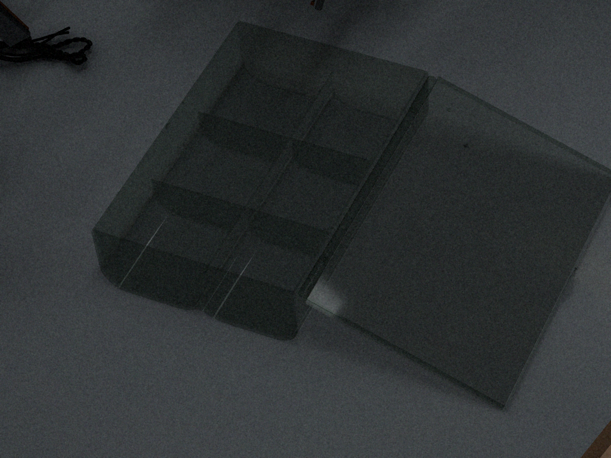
Q1. Can you estimate how far the surface at x=71, y=384 is from the clear divided box near x=398, y=162? (in cm) Leave out the unit.
A1. 22

Q2. From where this photo was taken, how far away is the surface at x=485, y=8? (in cm) Leave out the unit.
A2. 136

Q3. Please give distance of the surface at x=515, y=441 from the surface at x=314, y=380. (in cm) Leave out the unit.
A3. 11

Q4. depth of the surface at x=164, y=103
(in cm) Leave out the unit.
A4. 133

